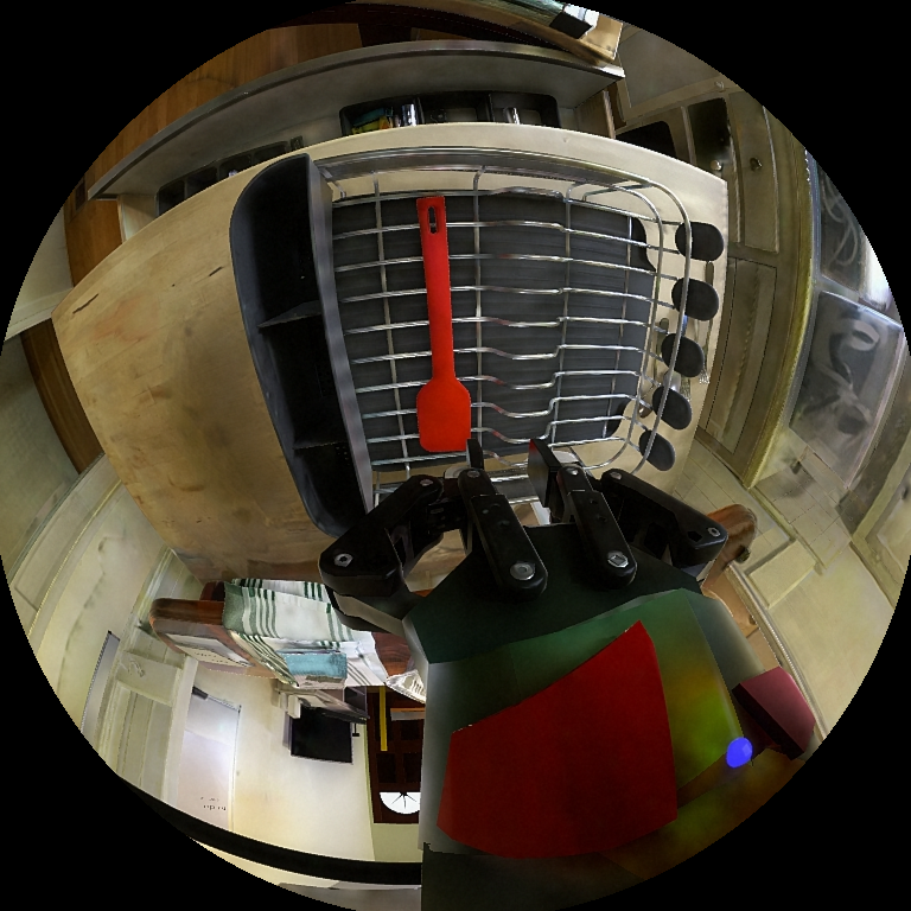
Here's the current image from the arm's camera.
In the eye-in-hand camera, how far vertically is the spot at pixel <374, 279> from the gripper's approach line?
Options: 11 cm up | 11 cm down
11 cm up
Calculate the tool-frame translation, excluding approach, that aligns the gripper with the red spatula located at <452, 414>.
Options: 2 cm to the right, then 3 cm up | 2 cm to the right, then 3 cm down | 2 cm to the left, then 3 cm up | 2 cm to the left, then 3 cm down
2 cm to the left, then 3 cm down
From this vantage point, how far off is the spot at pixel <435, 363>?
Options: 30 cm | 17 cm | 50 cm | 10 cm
30 cm
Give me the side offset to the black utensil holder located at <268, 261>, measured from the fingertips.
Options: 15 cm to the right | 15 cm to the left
15 cm to the left
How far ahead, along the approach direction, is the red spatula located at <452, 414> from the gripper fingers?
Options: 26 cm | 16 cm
16 cm
